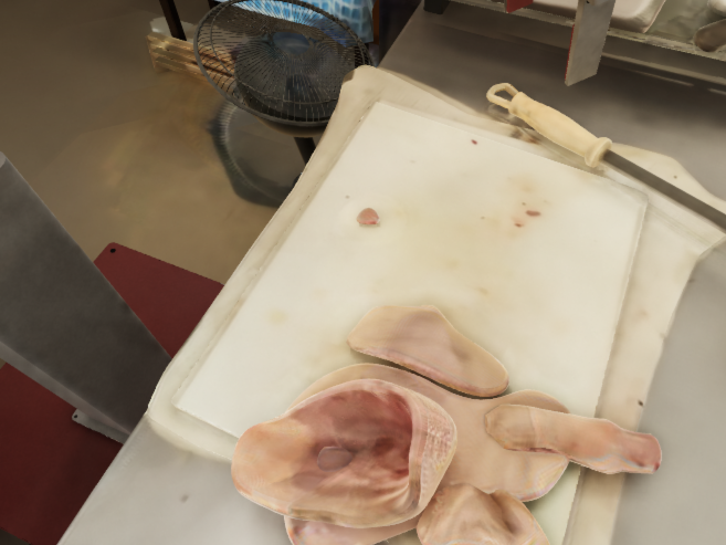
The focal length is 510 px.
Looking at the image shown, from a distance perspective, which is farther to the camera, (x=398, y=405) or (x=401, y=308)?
(x=401, y=308)

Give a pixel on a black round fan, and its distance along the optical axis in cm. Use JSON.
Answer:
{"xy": [313, 71], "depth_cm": 121.0}

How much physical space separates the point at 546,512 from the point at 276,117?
987mm

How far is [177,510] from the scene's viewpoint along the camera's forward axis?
1.078ft

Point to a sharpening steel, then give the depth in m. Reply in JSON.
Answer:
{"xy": [597, 152], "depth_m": 0.467}

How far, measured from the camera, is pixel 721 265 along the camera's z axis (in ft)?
1.422

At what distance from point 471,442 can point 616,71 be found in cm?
48.2

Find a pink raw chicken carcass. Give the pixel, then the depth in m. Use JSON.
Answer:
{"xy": [354, 498], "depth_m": 0.293}

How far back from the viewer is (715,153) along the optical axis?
20.19 inches

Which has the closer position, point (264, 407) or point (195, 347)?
point (264, 407)

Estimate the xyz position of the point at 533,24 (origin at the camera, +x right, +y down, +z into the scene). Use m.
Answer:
(0.209, -0.298, 0.641)

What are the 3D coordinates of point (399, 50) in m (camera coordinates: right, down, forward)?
(0.044, -0.253, 0.613)

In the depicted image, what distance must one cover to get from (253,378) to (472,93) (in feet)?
1.284

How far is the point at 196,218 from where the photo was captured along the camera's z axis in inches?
65.19

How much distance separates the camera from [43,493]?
2.887ft

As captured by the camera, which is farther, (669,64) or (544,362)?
(669,64)

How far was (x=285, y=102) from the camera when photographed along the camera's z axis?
3.776 feet

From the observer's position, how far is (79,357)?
27.34 inches

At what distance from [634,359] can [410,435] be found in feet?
0.642

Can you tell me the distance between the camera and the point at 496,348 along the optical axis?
0.381 metres
